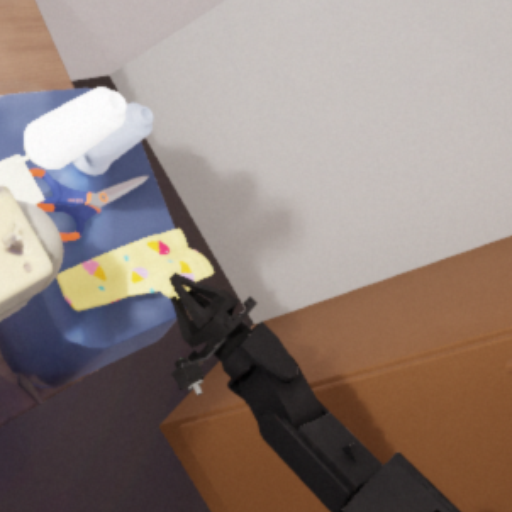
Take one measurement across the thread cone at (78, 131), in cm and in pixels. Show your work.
Real size: about 4.5 cm
Edges: (64, 104), (88, 149)
Size in the image = sqrt((88 - 64)^2 + (149 - 104)^2) = 51 px
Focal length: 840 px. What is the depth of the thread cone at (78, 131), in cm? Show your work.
Distance from the camera = focal length * real size / size in the image = 840 * 4.5 / 51 = 74.1 cm
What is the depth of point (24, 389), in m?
0.964
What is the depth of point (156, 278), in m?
1.048
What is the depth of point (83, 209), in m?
1.021
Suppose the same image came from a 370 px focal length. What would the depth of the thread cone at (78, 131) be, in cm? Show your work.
Distance from the camera = focal length * real size / size in the image = 370 * 4.5 / 51 = 32.6 cm
